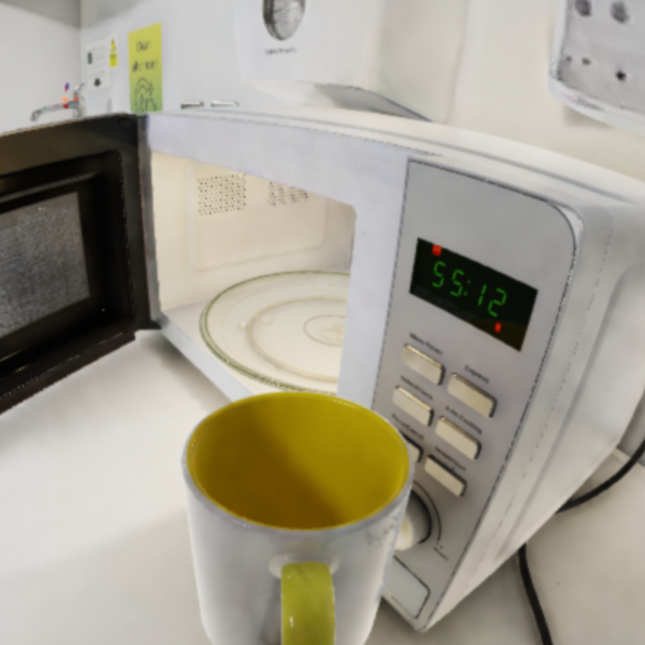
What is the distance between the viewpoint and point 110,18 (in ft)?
3.644

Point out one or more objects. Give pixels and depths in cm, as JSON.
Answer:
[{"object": "white cup", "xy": [332, 520], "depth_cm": 22.7}]

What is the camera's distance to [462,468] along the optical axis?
0.674 feet

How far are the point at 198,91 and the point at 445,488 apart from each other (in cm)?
89.0

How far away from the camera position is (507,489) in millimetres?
203

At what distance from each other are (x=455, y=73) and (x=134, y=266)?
392 millimetres

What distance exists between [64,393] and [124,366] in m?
0.072

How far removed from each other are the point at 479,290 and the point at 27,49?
1.620 m

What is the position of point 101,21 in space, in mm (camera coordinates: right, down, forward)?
(-575, -876, 1160)

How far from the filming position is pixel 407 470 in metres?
0.164

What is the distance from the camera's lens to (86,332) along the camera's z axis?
45.6 cm

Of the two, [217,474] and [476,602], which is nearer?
[217,474]

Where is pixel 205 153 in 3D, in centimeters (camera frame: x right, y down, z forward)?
(-8.5, -13.1, 36.6)

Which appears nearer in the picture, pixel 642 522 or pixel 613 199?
pixel 613 199

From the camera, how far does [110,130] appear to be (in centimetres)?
41.0

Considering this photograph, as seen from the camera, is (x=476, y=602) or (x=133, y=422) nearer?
(x=476, y=602)

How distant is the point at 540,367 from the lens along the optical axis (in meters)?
0.168

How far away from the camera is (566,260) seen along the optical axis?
0.497ft
